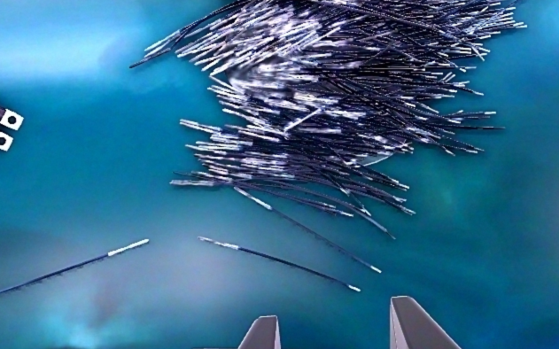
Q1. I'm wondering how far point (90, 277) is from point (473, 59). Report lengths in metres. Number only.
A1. 0.251

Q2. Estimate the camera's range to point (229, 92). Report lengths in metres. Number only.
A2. 0.425

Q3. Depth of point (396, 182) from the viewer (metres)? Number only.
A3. 0.409

